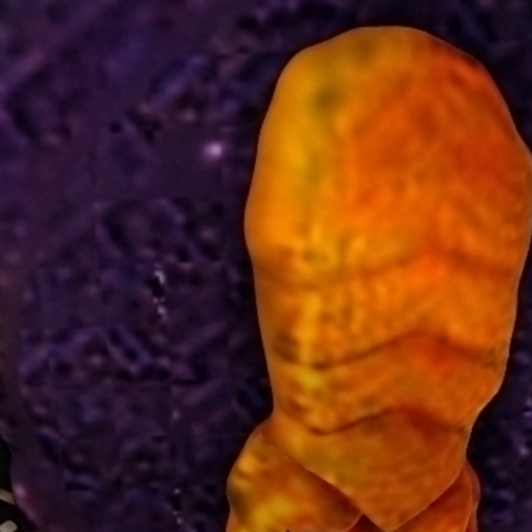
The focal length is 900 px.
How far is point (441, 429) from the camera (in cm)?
10.2
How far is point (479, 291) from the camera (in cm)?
9.4
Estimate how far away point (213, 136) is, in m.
0.102
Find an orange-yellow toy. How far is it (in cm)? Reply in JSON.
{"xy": [409, 160], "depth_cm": 8.9}
